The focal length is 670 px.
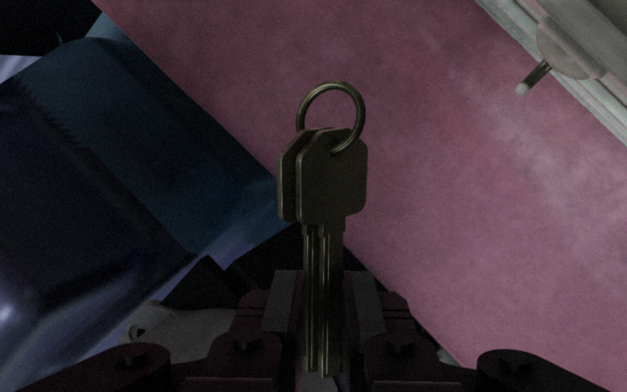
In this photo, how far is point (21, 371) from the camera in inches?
21.24

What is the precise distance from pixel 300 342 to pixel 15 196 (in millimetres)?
447

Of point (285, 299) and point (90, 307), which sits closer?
point (285, 299)

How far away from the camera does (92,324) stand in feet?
1.899

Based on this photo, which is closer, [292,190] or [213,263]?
[292,190]

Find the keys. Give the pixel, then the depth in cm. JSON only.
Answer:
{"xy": [324, 169], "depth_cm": 14.5}

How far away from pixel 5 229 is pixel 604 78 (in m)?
0.422

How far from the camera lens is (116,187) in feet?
2.050

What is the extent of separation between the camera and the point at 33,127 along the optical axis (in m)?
0.612

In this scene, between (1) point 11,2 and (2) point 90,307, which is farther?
(1) point 11,2

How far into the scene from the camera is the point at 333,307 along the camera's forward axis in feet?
0.512

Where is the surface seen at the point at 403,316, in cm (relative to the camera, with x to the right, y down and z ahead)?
(1.9, 2.5, 13.9)

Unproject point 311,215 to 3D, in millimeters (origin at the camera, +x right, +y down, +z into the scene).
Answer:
(0, 4, 145)

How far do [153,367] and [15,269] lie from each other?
0.409 meters

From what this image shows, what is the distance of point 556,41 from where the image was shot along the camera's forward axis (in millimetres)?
148

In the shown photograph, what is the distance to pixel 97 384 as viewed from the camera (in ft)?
0.332

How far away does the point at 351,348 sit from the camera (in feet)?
0.404

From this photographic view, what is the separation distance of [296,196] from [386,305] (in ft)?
0.100
